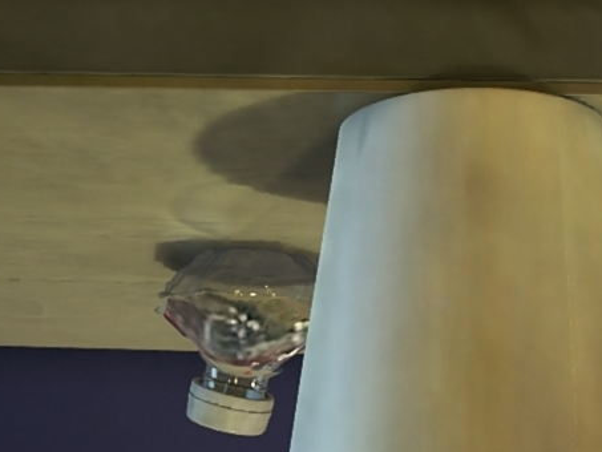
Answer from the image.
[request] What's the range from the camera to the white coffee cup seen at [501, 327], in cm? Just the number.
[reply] 20.3
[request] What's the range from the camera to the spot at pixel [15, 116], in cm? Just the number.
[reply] 25.0
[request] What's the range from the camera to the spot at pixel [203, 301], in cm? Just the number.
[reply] 35.6
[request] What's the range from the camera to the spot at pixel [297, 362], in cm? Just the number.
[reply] 67.0
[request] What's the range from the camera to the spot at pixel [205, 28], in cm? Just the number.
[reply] 23.2
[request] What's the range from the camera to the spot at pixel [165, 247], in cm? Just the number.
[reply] 38.0
